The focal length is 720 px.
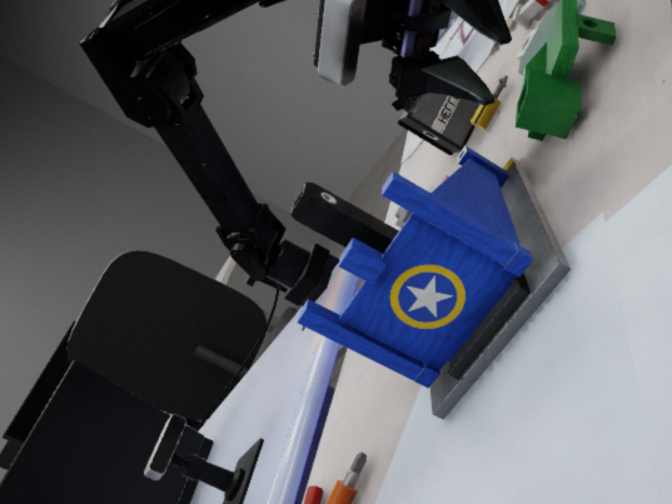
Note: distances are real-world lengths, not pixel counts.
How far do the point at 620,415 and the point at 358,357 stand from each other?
0.41 meters

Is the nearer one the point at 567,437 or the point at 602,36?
the point at 567,437

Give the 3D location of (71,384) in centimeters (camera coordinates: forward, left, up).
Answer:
(112.2, 40.2, -20.3)

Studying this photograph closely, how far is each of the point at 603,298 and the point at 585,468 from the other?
9.4 cm

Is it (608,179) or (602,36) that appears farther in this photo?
(602,36)

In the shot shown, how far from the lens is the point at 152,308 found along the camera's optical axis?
232.2 cm

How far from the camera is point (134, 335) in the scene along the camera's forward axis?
2.32 m

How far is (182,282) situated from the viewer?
234.0cm

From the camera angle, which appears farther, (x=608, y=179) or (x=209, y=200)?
(x=209, y=200)

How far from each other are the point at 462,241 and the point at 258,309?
2052 mm

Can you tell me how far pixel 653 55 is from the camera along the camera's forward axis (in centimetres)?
44.3

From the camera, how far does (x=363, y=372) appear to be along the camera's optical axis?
26.28 inches

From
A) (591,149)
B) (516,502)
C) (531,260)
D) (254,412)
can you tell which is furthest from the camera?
(254,412)

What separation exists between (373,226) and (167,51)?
1.541ft

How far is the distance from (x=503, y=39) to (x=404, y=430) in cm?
28.7

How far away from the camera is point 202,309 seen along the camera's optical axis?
7.782 ft

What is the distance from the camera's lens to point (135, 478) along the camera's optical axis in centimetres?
112.0

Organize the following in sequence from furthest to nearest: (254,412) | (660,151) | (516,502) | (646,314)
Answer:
(254,412)
(660,151)
(516,502)
(646,314)

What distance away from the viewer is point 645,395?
0.971 ft

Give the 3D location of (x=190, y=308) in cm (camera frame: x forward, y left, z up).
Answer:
(236.0, 46.8, -18.4)

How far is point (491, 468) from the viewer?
1.248 ft

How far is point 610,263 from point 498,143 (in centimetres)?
28.3

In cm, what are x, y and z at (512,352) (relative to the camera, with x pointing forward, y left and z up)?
(42.2, -10.6, -6.0)
